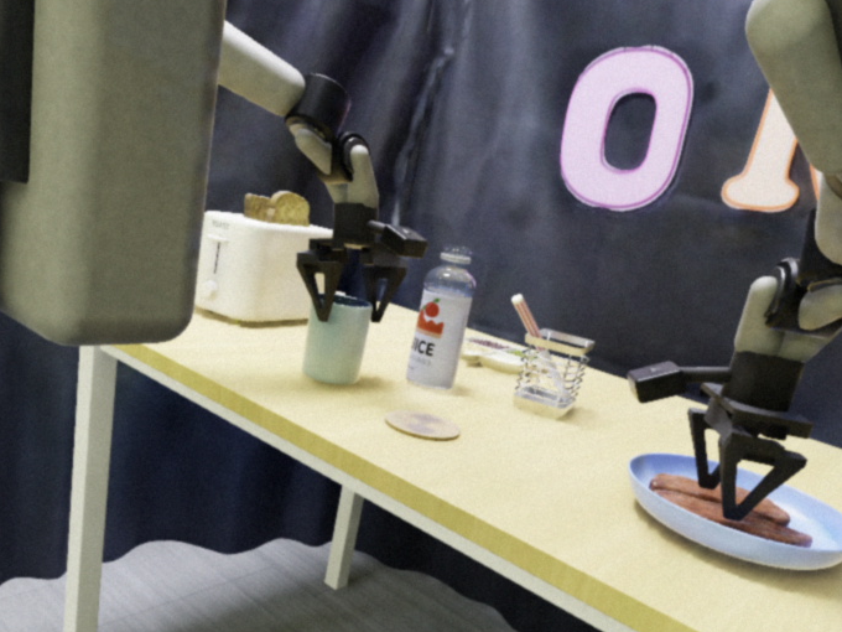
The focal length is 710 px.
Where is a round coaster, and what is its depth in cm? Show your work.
Pixel: (426, 430)
Edges: (385, 416), (459, 434)
Size in the image = sqrt((459 - 385)^2 + (434 - 416)^2) = 76 px
Physical size: about 8.7 cm
Distance from the camera = focal length * physical size / size in the image = 710 * 8.7 / 76 = 81.3 cm
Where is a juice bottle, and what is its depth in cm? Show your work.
Pixel: (446, 338)
Edges: (426, 387), (458, 245)
Size in the image = sqrt((458 - 426)^2 + (387 - 245)^2) = 146 px
Physical size: about 19.6 cm
Distance from the camera = focal length * physical size / size in the image = 710 * 19.6 / 146 = 95.3 cm
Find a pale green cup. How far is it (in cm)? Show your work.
Pixel: (336, 363)
Edges: (306, 332), (365, 343)
Size in the image = sqrt((365 - 306)^2 + (343 - 332)^2) = 60 px
Physical size: about 7.8 cm
Distance from the camera = focal length * physical size / size in the image = 710 * 7.8 / 60 = 92.3 cm
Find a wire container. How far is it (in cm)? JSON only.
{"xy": [531, 402], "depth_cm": 97.4}
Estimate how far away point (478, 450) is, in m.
0.782
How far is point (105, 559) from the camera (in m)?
1.737
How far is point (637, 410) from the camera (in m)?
1.101
